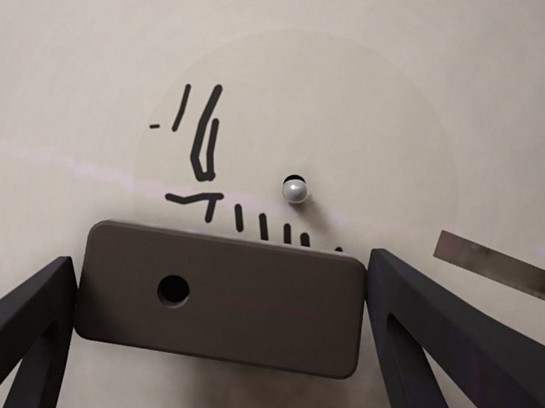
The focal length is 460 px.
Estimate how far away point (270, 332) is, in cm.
11.0
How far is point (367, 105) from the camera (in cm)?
14.3
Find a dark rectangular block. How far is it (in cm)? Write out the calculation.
Location: (269, 303)
Edges: (80, 274), (362, 319)
Apparent span = sqrt((362 - 80)**2 + (319 - 274)**2) = 286 px
Actual span ~ 6.8 cm
Depth = focal length * actual span / apparent span = 460 * 6.8 / 286 = 10.9 cm
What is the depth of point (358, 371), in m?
0.136
